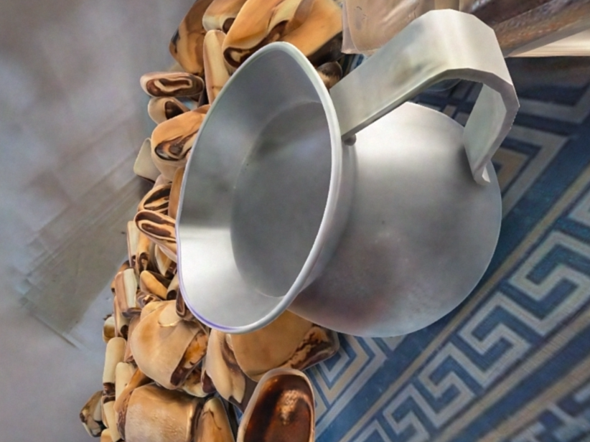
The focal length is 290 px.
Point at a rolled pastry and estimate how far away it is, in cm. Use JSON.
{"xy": [179, 89], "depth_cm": 50.6}
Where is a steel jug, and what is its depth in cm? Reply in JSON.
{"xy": [368, 204], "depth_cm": 13.5}
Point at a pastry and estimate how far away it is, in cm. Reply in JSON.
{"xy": [275, 430], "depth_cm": 15.2}
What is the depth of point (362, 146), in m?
0.138
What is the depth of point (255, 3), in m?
0.378
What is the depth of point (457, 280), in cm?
15.9
